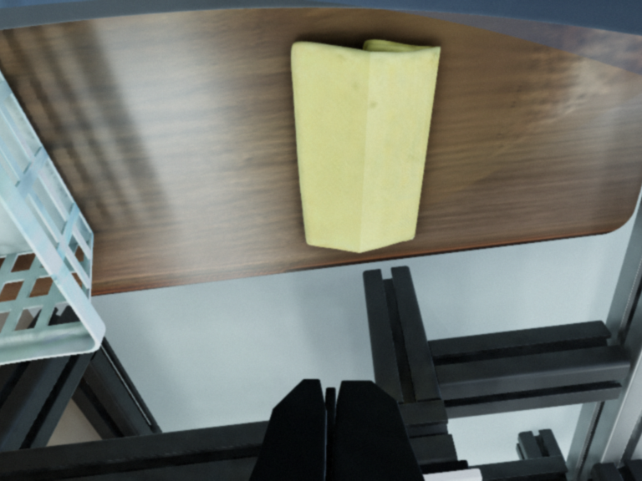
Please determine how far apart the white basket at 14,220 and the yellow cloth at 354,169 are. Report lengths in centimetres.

13.7 centimetres

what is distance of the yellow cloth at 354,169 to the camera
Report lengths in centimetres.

22.2 centimetres

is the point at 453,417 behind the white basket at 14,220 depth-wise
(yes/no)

yes

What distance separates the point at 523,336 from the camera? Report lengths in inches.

12.1 inches

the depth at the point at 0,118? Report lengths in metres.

0.224 metres

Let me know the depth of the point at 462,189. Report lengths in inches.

9.7 inches

